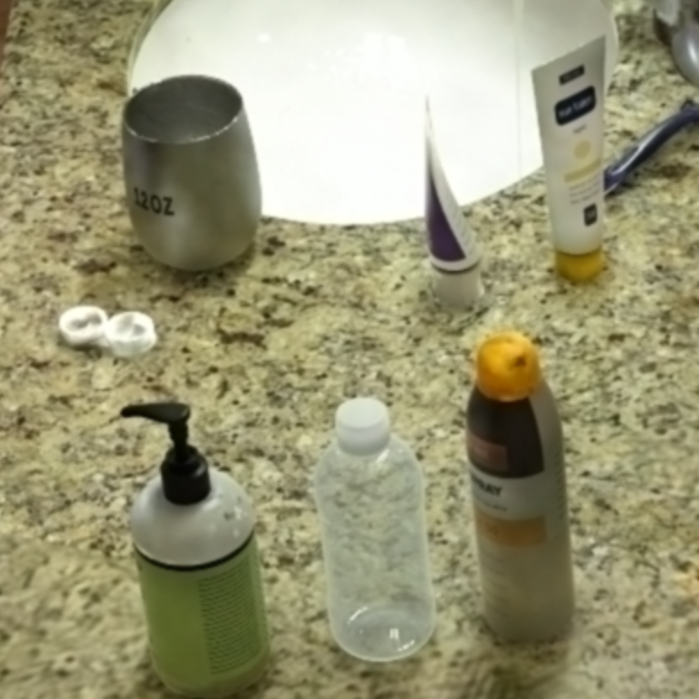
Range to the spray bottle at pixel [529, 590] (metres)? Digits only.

1.83

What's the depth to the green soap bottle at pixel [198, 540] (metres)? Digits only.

1.77

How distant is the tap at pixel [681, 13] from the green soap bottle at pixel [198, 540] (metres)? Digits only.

0.70

